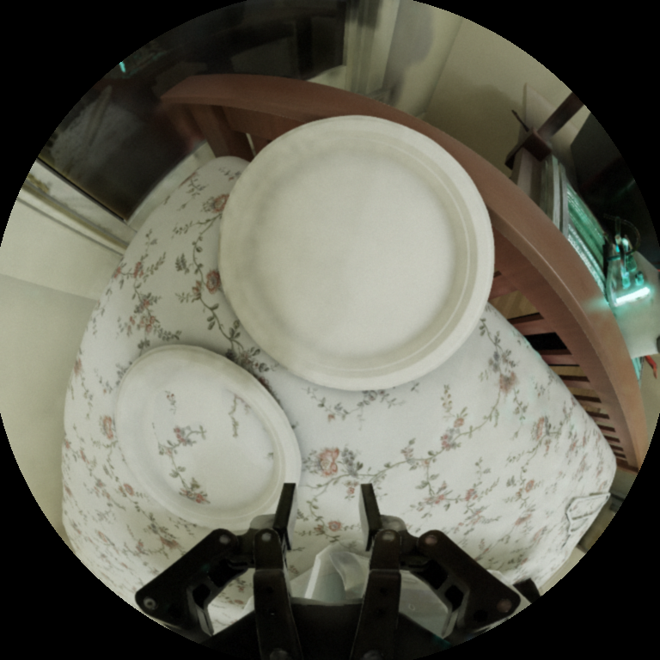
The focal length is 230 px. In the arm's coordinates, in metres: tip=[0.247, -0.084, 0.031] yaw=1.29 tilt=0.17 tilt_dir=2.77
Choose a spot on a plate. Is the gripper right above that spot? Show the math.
Plate: at (348, 279)
Going straight down, the gripper lands at: (327, 429)
Error right in the picture ≈ 0.018 m
Error up in the picture ≈ 0.150 m
Picture right, in the arm's axes = (cos(yaw), sin(yaw)) = (cos(1.29), sin(1.29)) = (0.277, 0.961)
Picture up, in the arm's axes = (-sin(yaw), cos(yaw)) = (-0.961, 0.277)
Move = error right × picture right + error up × picture up = 0.018 × (0.277, 0.961) + 0.150 × (-0.961, 0.277) = (-0.139, 0.059) m
Target = tip + move = (0.247, -0.084) + (-0.139, 0.059) = (0.108, -0.025) m
Distance to move = √((-0.139)² + 0.059²) = 0.151 m
Lined up (within 0.02 m)? 0.151 ≥ 0.02, so no
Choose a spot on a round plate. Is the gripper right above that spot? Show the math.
Round plate: at (245, 493)
Going straight down, the gripper lands at: (327, 429)
Error right in the picture ≈ -0.103 m
Error up in the picture ≈ -0.095 m
Picture right, in the arm's axes = (cos(yaw), sin(yaw)) = (cos(1.29), sin(1.29)) = (0.277, 0.961)
Picture up, in the arm's axes = (-sin(yaw), cos(yaw)) = (-0.961, 0.277)
Move = error right × picture right + error up × picture up = -0.103 × (0.277, 0.961) + (-0.095) × (-0.961, 0.277) = (0.063, -0.125) m
Target = tip + move = (0.247, -0.084) + (0.063, -0.125) = (0.310, -0.209) m
Distance to move = √(0.063² + (-0.125)²) = 0.140 m
Lined up (within 0.02 m)? 0.140 ≥ 0.02, so no
